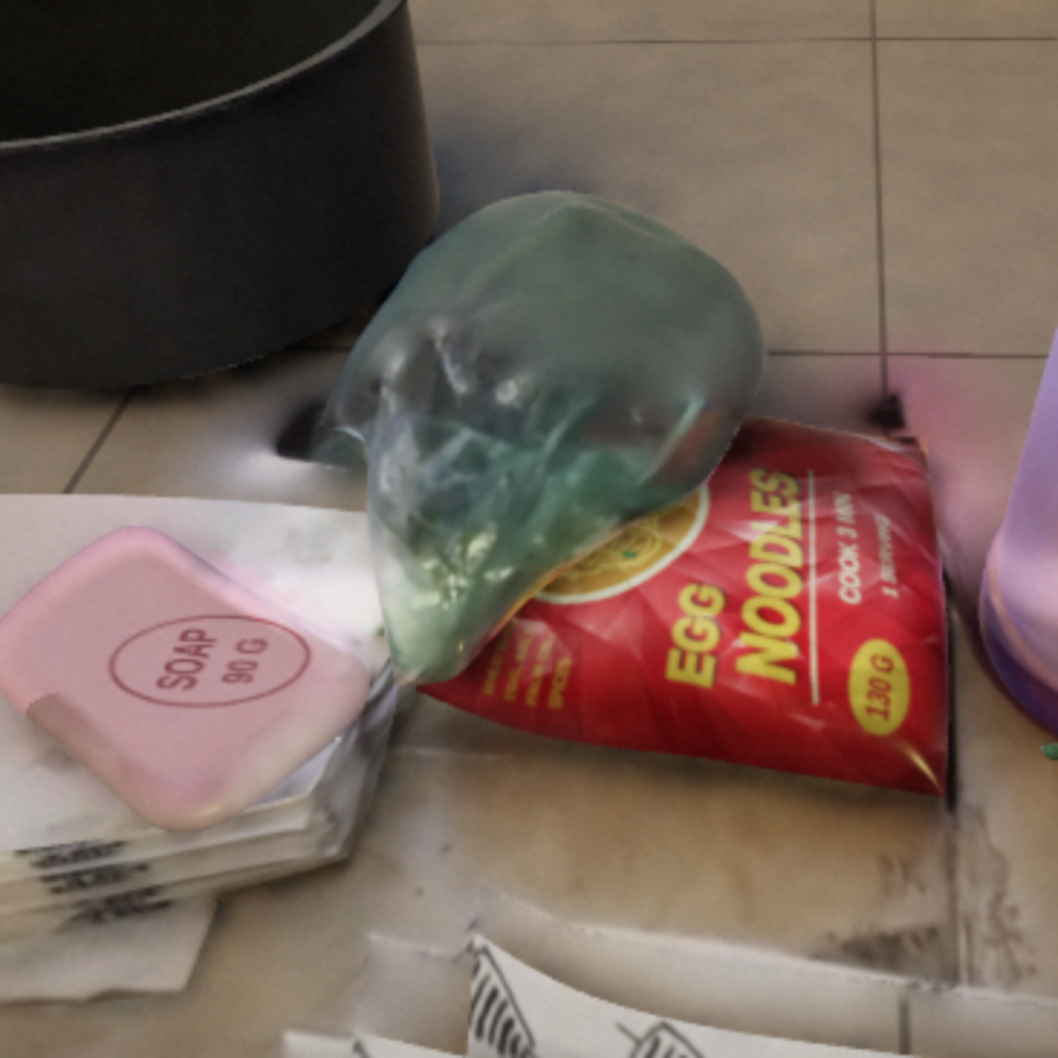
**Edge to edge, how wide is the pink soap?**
6.7cm

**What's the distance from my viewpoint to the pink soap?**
33.1cm

